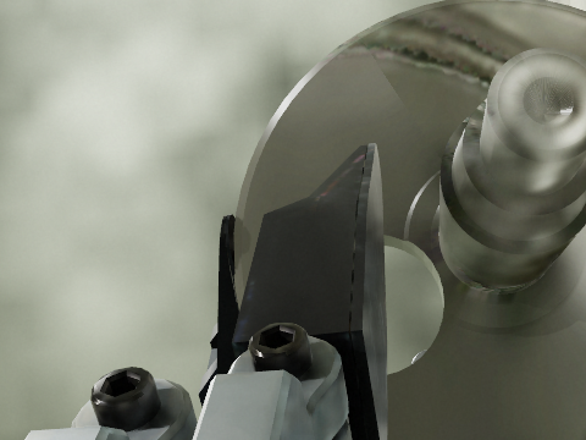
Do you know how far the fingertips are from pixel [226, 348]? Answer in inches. 2.7 in
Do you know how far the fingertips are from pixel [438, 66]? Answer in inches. 1.5 in
